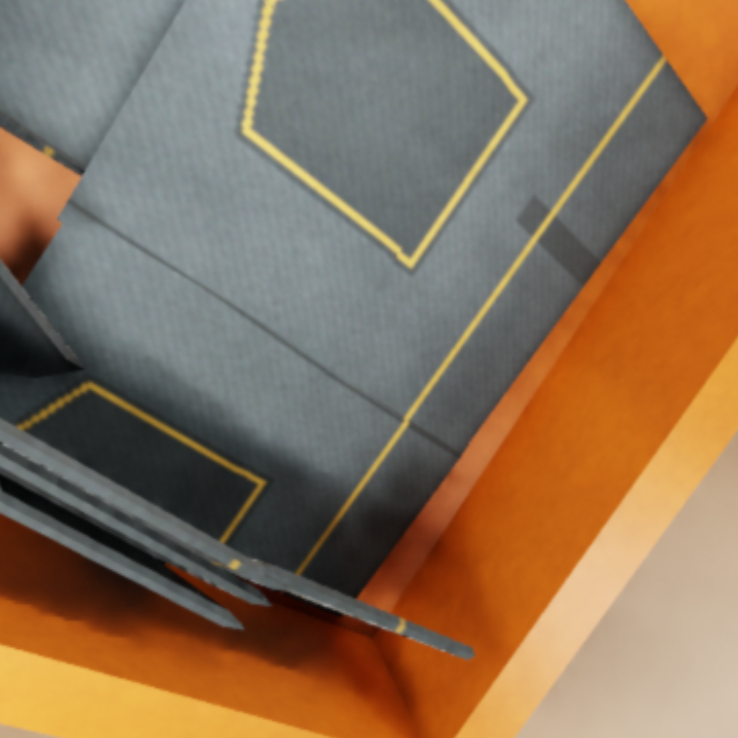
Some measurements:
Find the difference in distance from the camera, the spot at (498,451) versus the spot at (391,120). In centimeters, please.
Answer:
Estimated 5.5 centimeters.
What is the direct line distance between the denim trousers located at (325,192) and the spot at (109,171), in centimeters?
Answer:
Close to 5.9 centimeters.
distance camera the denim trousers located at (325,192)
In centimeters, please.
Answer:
Maybe 20.9 centimeters.
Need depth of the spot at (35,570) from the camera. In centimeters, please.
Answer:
The depth is 19.3 centimeters.
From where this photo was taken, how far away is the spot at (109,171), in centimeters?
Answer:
19.1 centimeters or so.
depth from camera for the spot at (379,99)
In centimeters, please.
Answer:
Maybe 20.7 centimeters.
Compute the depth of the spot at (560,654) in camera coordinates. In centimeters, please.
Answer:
About 21.3 centimeters.
